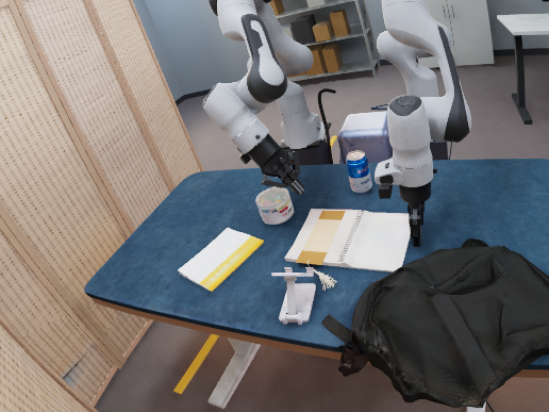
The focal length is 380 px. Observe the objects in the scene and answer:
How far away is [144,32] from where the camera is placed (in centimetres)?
211.0

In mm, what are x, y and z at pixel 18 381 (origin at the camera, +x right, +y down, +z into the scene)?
(-487, 348, 565)

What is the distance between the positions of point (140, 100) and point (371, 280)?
5.585ft

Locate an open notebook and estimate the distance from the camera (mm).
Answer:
[369,239], 932 mm

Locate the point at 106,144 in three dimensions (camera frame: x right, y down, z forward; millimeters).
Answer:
(-802, -301, 1690)

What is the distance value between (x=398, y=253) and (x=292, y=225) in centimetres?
33.2

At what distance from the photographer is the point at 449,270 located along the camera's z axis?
29.73 inches

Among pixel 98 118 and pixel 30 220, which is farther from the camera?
pixel 98 118

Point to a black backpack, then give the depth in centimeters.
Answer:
(443, 316), 65.3 centimeters

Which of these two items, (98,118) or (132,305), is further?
(98,118)

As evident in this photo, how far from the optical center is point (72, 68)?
1490 mm

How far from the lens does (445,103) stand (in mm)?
738

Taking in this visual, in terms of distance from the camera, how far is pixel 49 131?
1368 mm

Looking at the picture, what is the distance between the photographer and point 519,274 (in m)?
0.662

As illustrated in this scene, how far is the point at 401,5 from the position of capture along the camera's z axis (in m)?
0.727

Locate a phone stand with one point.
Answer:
[296,312]

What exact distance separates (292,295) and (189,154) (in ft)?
6.296

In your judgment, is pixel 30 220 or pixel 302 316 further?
pixel 30 220

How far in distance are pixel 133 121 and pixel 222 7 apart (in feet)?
3.758

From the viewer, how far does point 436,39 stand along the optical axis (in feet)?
2.370

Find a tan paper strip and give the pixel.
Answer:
[312,247]
